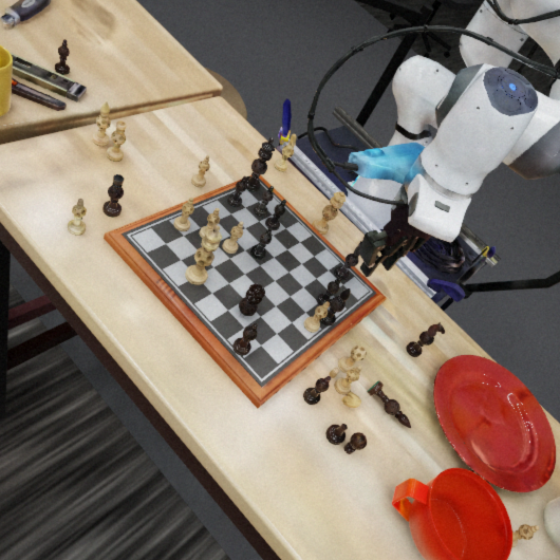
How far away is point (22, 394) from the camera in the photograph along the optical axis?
65.94 inches

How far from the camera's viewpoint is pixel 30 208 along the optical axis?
2.872ft

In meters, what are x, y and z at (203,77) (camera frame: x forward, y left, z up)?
(1.294, 0.183, 0.484)

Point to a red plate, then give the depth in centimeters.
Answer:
[477,387], 100.5 centimeters

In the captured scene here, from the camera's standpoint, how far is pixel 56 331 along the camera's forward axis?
150.2 cm

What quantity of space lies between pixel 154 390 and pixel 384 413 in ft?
1.24

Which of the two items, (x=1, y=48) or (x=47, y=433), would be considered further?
(x=47, y=433)

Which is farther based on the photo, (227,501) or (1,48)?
(1,48)

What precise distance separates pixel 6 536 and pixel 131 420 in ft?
1.48

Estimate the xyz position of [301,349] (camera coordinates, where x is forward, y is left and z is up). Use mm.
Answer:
(881, -36, -114)

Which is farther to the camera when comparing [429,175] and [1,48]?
[1,48]

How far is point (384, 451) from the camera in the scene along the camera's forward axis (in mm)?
844

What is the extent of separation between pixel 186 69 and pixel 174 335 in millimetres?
746

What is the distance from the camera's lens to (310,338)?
35.50 inches

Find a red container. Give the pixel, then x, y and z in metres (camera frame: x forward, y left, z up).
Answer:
(455, 527), at (0.807, -0.267, -0.376)

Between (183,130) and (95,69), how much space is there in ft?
0.75

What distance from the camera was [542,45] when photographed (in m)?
0.77

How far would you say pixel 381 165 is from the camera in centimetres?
72.1

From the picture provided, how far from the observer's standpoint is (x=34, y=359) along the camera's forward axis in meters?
1.75
